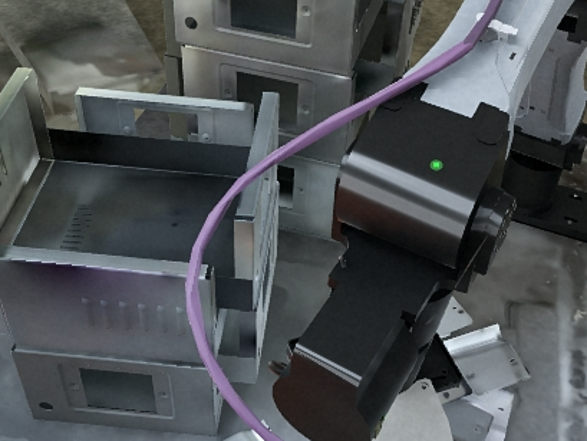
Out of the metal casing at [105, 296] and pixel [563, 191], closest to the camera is the metal casing at [105, 296].
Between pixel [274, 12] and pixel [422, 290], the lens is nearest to pixel [422, 290].
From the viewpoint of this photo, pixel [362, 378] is 36 cm away.
